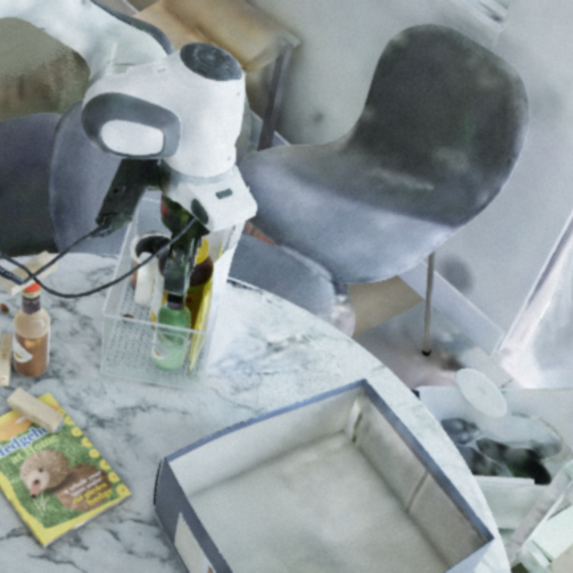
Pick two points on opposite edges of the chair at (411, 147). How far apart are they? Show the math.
Physical size ≈ 61.1 cm
Opposite edges: (323, 277), (482, 46)
Size in the image = √((482 - 323)² + (277 - 46)²) = 280 px
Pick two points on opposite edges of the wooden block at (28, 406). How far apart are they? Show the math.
Physical size ≈ 7.9 cm
Opposite edges: (10, 395), (59, 425)
Size in the image = √((59 - 10)² + (425 - 395)²) = 57 px
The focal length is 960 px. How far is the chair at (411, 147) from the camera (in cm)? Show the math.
Distance = focal length · physical size / size in the image = 960 · 61.1 / 280 = 209.5 cm
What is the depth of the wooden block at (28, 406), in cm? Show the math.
Distance = focal length · physical size / size in the image = 960 · 7.9 / 57 = 133.1 cm
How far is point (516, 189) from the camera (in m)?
2.266
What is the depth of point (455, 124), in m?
2.140
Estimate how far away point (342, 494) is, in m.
1.268
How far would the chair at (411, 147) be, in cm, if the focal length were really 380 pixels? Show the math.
Distance = focal length · physical size / size in the image = 380 · 61.1 / 280 = 82.9 cm
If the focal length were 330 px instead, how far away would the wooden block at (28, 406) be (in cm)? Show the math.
Distance = focal length · physical size / size in the image = 330 · 7.9 / 57 = 45.7 cm
